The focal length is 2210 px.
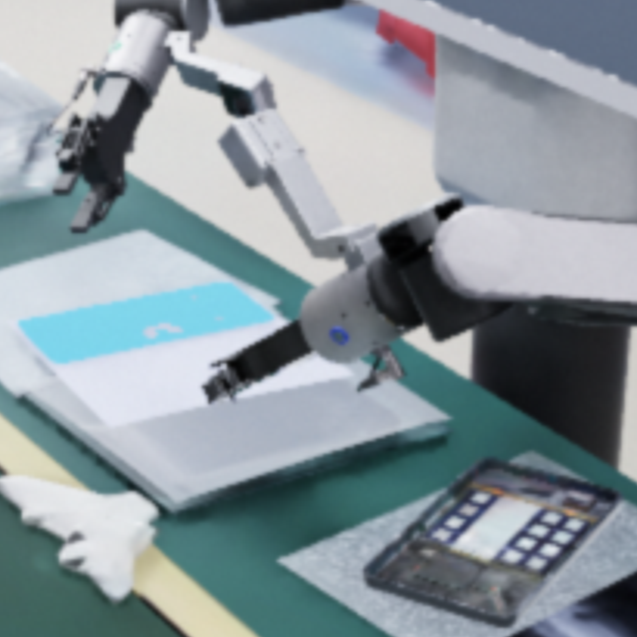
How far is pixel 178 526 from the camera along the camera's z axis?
1589mm

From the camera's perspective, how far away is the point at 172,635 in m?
1.468

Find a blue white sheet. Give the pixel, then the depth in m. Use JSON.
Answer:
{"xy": [156, 389], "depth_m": 1.735}

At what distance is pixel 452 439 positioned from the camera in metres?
1.713

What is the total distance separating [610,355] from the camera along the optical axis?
1.812 meters

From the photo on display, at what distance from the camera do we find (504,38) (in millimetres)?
966

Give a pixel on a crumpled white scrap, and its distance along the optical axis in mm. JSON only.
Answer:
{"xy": [85, 523], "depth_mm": 1571}

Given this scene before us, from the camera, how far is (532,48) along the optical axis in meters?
0.952

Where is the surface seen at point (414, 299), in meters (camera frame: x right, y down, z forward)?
(0.062, -0.012, 1.429)

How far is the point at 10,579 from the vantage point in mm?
1529

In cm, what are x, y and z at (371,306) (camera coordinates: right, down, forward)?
(3.4, -0.8, 144.4)

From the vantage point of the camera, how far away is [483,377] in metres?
1.838

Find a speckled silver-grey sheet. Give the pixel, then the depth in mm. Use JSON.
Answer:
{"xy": [408, 623], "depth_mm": 1473}
